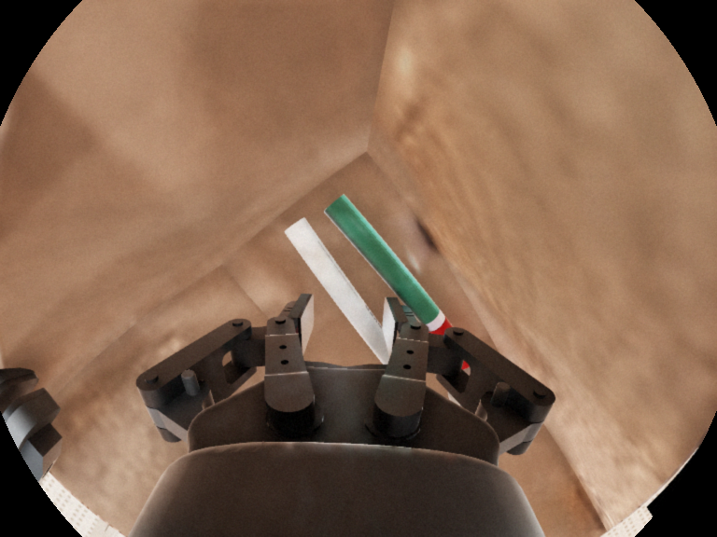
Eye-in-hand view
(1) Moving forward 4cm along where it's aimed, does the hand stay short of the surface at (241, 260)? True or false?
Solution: false
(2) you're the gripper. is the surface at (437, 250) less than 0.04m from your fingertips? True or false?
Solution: false
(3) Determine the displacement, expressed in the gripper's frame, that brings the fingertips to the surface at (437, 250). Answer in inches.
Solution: 2.2in right, 1.4in up, 0.6in forward
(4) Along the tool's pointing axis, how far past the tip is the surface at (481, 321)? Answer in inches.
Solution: 0.6in
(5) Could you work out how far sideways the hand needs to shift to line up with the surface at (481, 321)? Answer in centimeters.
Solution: 9.4cm right
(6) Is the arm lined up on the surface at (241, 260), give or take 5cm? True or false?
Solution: false
